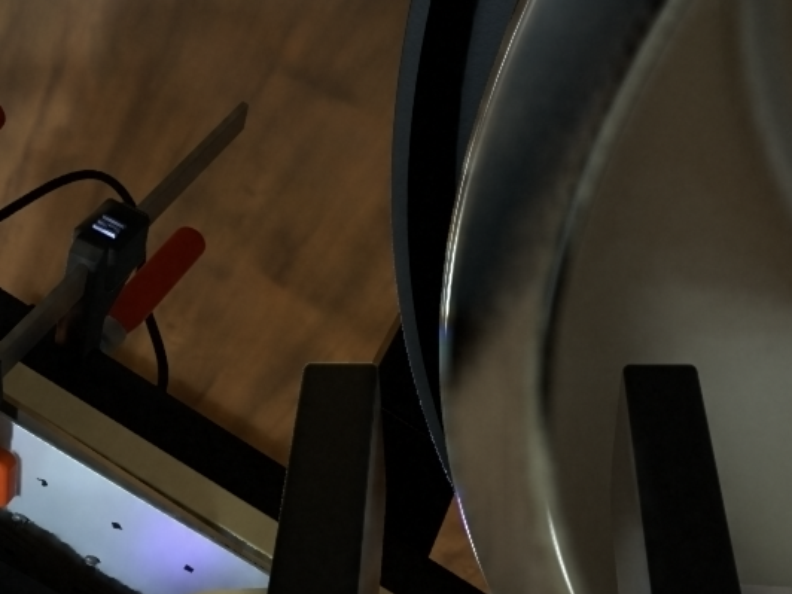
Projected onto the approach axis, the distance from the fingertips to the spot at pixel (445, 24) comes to 30mm.
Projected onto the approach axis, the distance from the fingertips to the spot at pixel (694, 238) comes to 78mm.
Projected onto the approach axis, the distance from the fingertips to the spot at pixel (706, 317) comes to 69mm.
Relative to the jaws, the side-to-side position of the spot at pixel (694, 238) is 37mm to the right.
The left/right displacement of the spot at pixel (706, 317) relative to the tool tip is 39mm to the right.
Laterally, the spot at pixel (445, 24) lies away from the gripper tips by 6mm to the left.
